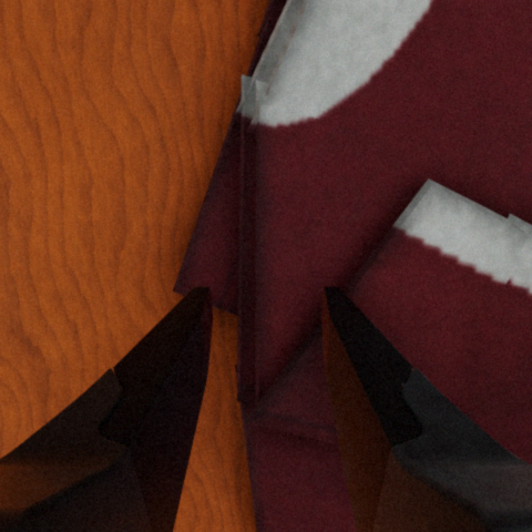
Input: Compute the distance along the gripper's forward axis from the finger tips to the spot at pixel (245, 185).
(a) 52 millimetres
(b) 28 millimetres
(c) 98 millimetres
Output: b
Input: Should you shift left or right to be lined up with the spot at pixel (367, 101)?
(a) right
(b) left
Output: a
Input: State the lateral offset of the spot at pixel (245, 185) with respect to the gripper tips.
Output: Left: 6 millimetres
